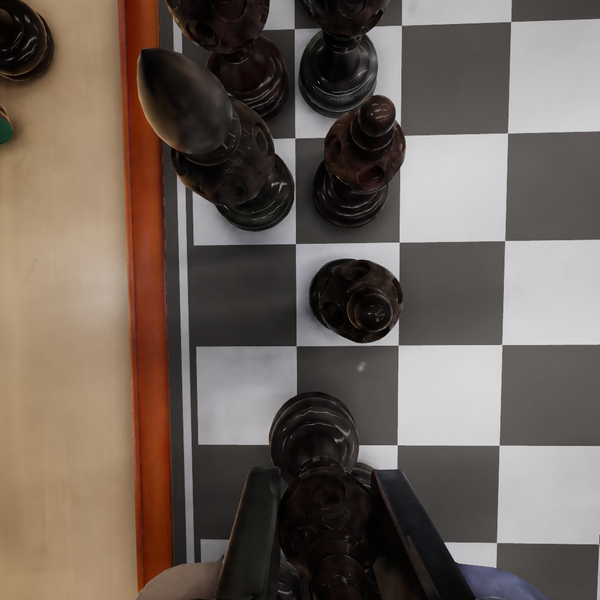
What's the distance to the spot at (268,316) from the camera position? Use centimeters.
It's 14.6 centimeters away.
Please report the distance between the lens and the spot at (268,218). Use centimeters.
The depth is 13.3 centimeters.
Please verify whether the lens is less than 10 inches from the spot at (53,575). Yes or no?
Yes
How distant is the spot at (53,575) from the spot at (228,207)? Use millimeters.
I'd say 192 millimeters.
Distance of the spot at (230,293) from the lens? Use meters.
0.146 meters from the camera.
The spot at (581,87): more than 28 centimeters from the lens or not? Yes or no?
No
